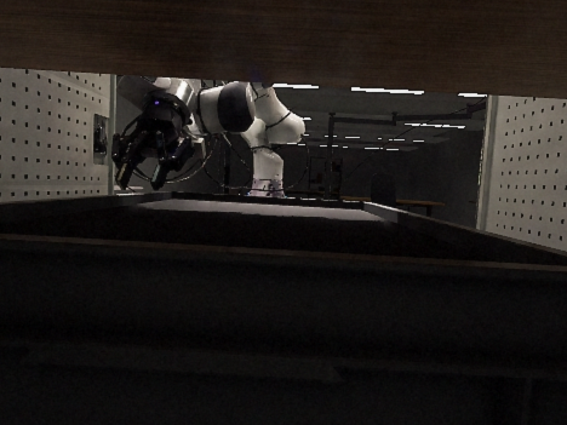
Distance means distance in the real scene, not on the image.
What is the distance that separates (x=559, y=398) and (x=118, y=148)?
632 millimetres

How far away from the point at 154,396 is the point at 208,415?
2.7 cm

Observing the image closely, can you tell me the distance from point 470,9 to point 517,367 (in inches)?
10.88

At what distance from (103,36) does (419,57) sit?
34.8 centimetres

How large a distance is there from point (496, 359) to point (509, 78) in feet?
1.41

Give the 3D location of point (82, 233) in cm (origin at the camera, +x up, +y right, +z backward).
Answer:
(-1.4, -13.7, -26.6)

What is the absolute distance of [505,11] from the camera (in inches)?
12.22

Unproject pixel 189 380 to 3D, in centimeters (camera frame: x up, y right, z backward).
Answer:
(-7.8, -4.3, -18.0)

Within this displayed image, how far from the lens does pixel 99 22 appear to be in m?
0.39

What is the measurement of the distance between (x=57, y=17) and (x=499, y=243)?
440 mm

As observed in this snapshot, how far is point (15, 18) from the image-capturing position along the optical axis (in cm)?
39.1

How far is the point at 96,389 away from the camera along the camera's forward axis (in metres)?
0.18

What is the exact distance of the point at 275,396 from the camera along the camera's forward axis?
7.07 inches

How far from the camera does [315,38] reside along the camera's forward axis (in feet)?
1.28

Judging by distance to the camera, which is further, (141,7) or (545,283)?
(141,7)

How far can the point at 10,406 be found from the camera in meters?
0.18

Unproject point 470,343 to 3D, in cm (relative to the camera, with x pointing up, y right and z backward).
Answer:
(-5.8, 8.3, -17.2)

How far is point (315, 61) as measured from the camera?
0.46m

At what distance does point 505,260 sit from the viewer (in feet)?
0.83
